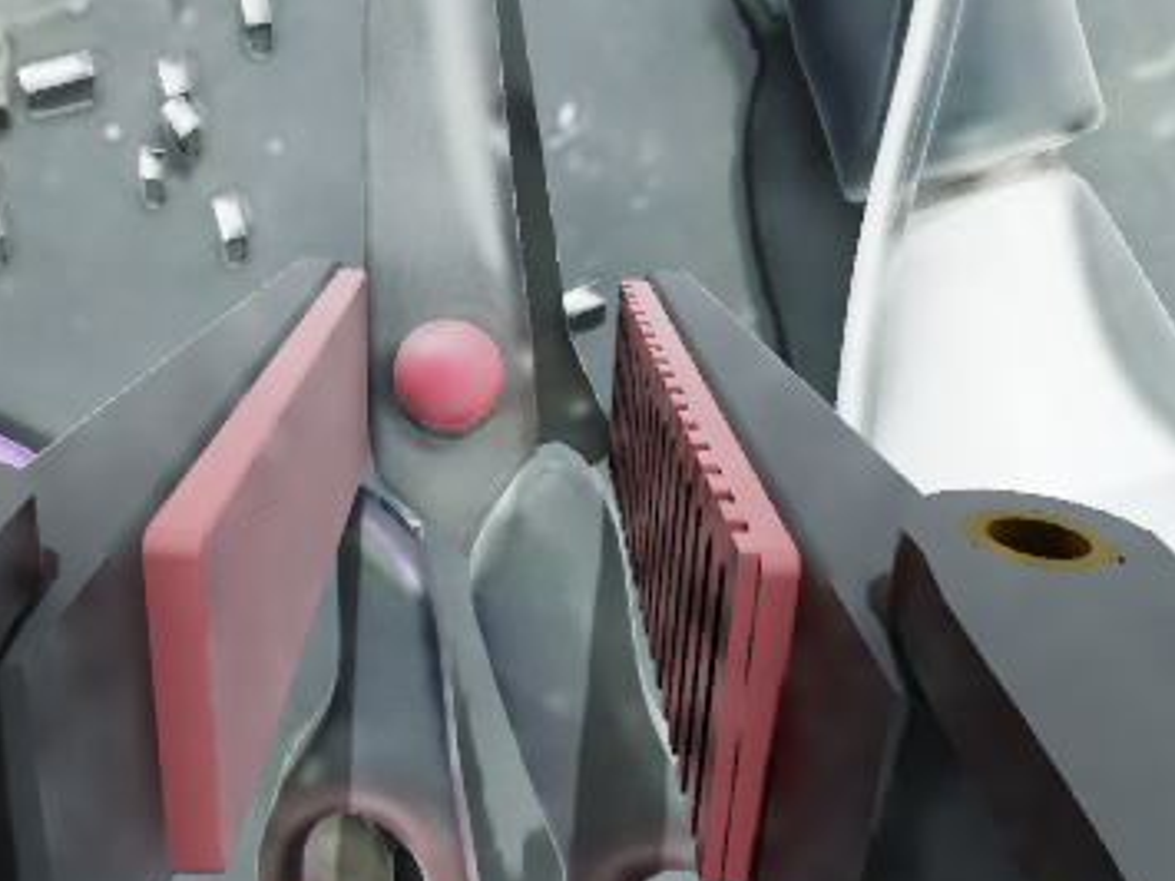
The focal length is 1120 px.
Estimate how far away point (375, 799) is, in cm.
13.5
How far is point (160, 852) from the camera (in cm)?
6.1
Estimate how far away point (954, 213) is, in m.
0.17
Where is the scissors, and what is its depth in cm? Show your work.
Pixel: (445, 395)
Opposite edges: (368, 425), (585, 374)
Apparent span = √((585 - 368)² + (425 - 374)²) = 223 px
Actual span ≈ 2.5 cm
Distance from the camera = focal length × actual span / apparent span = 1120 × 2.5 / 223 = 12.6 cm
